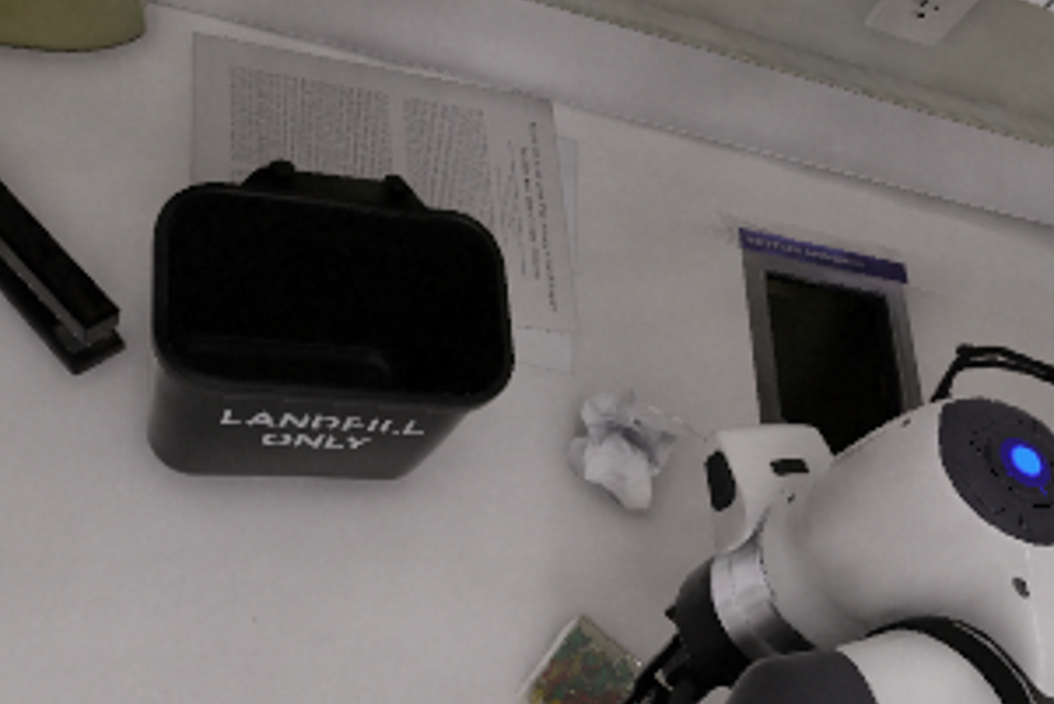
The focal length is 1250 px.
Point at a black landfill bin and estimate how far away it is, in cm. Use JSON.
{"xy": [257, 313], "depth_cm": 79.3}
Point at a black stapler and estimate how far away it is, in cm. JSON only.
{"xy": [92, 327], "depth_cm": 72.5}
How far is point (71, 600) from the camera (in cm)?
71.4
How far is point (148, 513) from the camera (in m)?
0.752
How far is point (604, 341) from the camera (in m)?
0.951
